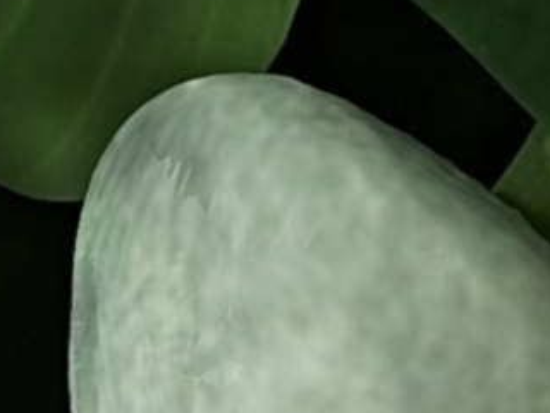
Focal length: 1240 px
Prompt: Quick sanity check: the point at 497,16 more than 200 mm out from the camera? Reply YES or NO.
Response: NO

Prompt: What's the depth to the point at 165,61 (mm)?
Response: 138 mm

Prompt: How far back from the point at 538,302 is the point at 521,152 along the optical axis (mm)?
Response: 43 mm

